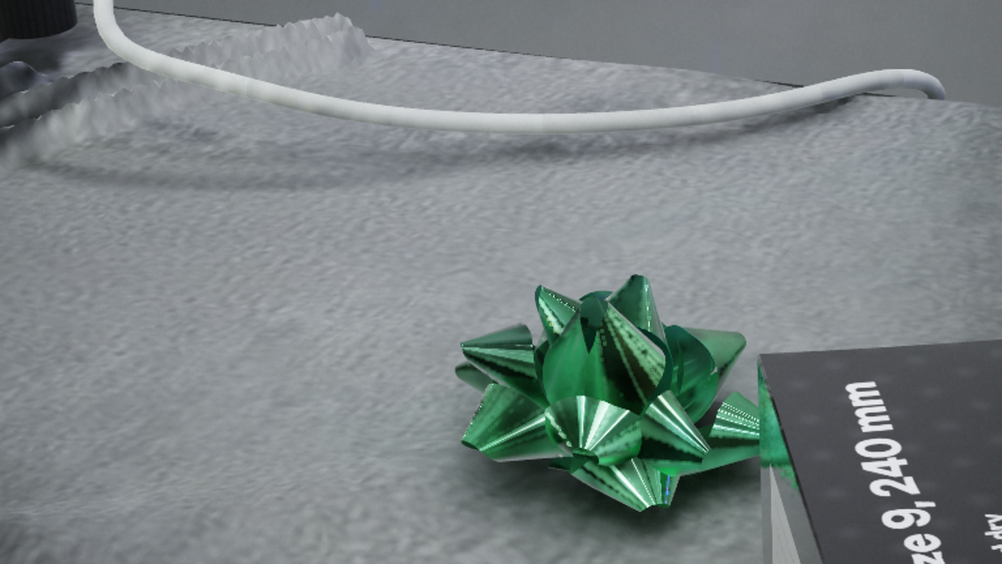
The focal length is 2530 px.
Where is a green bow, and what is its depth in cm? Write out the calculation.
Position in the image: (654, 388)
Opposite edges: (476, 410), (725, 383)
Size in pixels = √((725 - 476)² + (410 - 383)²) = 250 px
Real size ≈ 5.2 cm
Distance = focal length · real size / size in pixels = 2530 · 5.2 / 250 = 52.6 cm
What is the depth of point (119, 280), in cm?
61.0
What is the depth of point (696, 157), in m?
0.661
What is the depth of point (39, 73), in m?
0.737
